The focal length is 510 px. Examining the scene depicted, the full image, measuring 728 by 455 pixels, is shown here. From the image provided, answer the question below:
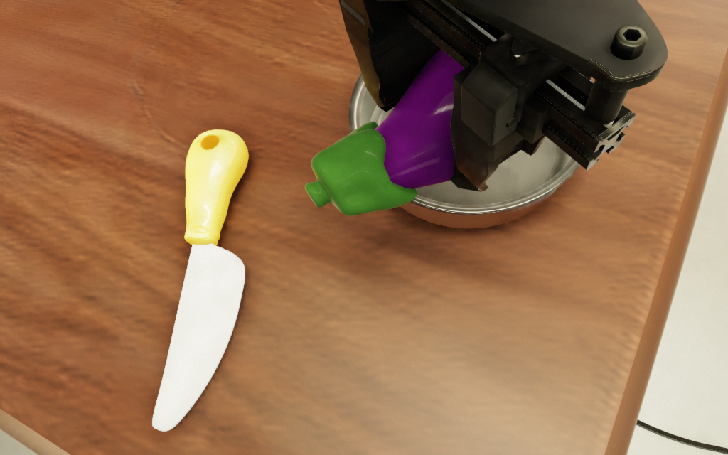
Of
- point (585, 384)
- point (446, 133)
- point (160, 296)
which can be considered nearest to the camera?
point (446, 133)

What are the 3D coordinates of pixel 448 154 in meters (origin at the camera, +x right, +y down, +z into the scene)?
(0.024, -0.021, 0.146)

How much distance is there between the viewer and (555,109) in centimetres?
10.4

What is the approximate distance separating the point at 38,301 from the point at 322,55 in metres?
0.177

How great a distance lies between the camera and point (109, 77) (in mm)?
280

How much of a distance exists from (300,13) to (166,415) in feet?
0.691

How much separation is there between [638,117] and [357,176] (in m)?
0.150

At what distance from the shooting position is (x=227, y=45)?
0.278m

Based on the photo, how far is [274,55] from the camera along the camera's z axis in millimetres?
270

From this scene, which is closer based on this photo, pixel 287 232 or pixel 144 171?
pixel 287 232

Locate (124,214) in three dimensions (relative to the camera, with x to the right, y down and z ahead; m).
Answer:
(-0.112, -0.006, 0.241)

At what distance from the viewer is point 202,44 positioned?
28.1 cm

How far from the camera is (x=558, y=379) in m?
0.185

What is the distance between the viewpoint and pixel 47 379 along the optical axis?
0.212 metres

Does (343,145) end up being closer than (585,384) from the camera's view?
Yes

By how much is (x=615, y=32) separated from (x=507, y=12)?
0.019 metres

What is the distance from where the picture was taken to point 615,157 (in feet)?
0.718

